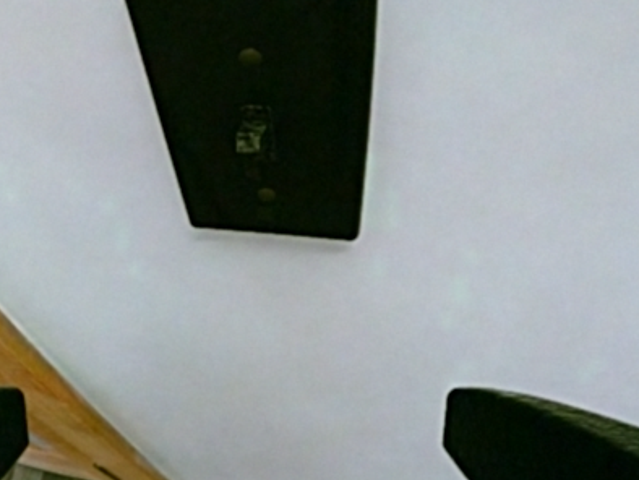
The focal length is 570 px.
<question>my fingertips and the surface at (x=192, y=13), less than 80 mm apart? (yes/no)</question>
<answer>No</answer>
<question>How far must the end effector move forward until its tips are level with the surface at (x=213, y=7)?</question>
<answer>51 mm</answer>
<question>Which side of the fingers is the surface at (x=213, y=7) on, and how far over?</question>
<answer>Left 7 mm</answer>
